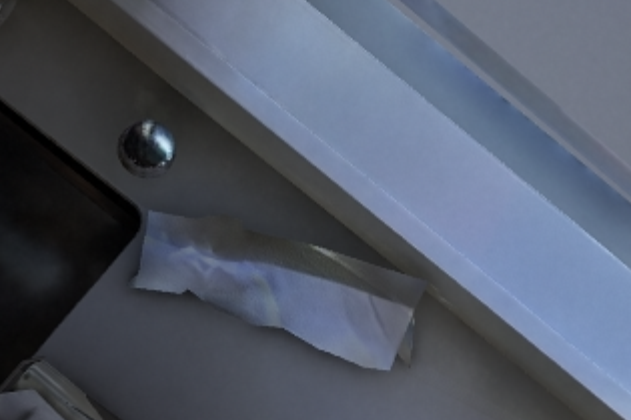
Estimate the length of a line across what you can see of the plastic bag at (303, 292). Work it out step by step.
Physical size ~ 22.4 cm
Opposite edges: (144, 240), (406, 327)
Size in the image = sqrt((406 - 144)**2 + (327 - 240)**2) = 276 px
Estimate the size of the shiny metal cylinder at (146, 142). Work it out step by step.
Physical size ~ 4.3 cm
Opposite edges: (146, 120), (146, 174)
Size in the image = 174 - 120 = 54 px
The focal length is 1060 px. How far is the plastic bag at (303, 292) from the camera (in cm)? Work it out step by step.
Depth = focal length * physical size / size in the image = 1060 * 22.4 / 276 = 86.0 cm
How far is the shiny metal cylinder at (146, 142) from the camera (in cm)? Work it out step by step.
Depth = focal length * physical size / size in the image = 1060 * 4.3 / 54 = 84.4 cm
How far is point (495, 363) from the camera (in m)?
0.939
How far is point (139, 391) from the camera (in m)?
0.854
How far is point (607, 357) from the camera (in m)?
0.861
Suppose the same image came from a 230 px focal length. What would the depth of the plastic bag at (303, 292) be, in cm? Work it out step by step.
Depth = focal length * physical size / size in the image = 230 * 22.4 / 276 = 18.7 cm
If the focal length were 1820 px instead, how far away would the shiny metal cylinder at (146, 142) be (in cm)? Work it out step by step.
Depth = focal length * physical size / size in the image = 1820 * 4.3 / 54 = 144.9 cm
